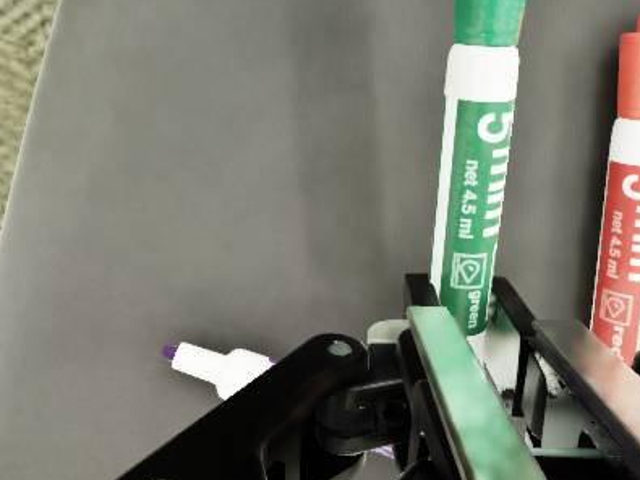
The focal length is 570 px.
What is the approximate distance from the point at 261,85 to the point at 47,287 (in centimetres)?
10.9

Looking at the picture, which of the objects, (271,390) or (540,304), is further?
(540,304)

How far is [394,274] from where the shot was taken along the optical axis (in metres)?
0.196

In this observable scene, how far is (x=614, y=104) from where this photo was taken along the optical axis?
170 mm

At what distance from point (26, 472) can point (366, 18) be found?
211 mm

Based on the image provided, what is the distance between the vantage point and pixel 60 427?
0.227 metres

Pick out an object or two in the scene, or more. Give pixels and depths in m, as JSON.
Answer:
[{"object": "green marker", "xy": [465, 201], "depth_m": 0.143}, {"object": "red marker", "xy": [634, 150], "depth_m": 0.159}]

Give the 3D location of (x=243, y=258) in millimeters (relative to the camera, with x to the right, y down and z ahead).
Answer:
(-26, 5, 200)

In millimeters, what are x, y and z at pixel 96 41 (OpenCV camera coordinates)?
(-74, -66, 184)

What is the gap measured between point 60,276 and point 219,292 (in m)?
0.058

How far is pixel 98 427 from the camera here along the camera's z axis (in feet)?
0.739

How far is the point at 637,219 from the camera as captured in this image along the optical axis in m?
0.164

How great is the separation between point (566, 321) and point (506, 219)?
7.2 cm

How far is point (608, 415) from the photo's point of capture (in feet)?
0.295

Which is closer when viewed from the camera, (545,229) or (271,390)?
(271,390)

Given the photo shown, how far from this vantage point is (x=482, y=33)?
0.126m

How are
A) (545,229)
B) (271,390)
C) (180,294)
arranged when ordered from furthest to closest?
(180,294) > (545,229) > (271,390)

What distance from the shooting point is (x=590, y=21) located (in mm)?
162
